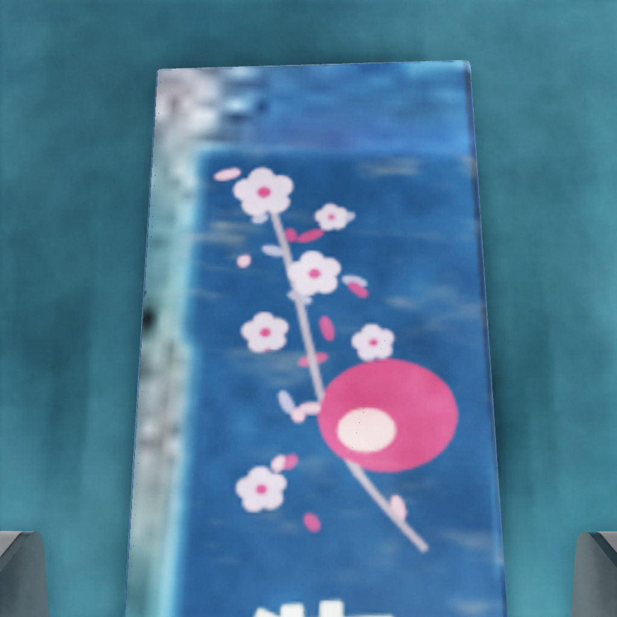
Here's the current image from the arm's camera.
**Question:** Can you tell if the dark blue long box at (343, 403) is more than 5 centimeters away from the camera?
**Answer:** Yes

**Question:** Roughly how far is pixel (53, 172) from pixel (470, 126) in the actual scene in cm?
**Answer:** Approx. 8.8 centimeters

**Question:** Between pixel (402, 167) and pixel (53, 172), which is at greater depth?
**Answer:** Pixel (53, 172)

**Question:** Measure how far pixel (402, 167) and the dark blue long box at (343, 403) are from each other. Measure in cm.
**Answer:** Approx. 4.2 centimeters

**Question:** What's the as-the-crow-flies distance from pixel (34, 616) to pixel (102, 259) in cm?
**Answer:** Approx. 7.2 centimeters

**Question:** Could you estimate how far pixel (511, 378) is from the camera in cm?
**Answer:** Approx. 14.4 centimeters

